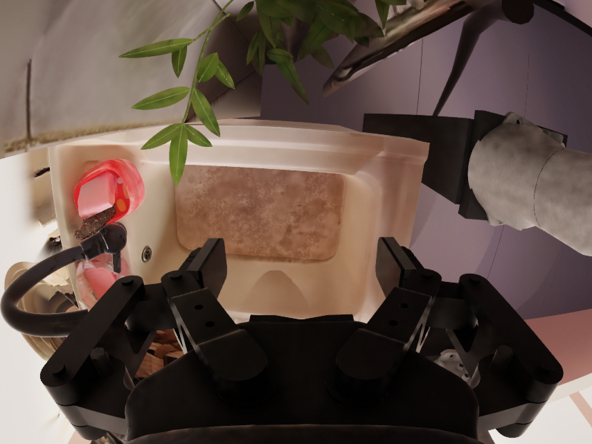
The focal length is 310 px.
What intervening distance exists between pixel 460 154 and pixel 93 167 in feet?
1.950

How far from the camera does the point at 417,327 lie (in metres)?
0.075

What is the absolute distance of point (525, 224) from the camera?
13.37 inches

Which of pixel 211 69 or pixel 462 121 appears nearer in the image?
pixel 211 69

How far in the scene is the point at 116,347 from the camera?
79mm

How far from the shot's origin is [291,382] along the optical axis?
2.50 inches

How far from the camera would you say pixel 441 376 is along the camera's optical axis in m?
0.061

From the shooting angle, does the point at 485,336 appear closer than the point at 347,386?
No

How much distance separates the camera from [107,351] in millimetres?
73

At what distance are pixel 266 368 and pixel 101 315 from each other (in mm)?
60

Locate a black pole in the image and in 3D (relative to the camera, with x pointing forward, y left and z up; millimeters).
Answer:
(516, 11), at (180, -201, 190)

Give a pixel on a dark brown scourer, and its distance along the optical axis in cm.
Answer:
(93, 222), 39.6 cm

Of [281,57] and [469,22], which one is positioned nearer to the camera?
[281,57]

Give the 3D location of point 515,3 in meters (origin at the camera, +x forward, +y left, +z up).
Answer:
(0.176, -0.198, 0.196)

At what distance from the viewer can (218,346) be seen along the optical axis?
63 mm

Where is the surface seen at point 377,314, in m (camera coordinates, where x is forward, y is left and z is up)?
(0.078, -0.022, -0.025)

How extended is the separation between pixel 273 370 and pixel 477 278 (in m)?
0.079

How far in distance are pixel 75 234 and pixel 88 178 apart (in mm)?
95

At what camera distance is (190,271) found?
11.4 cm
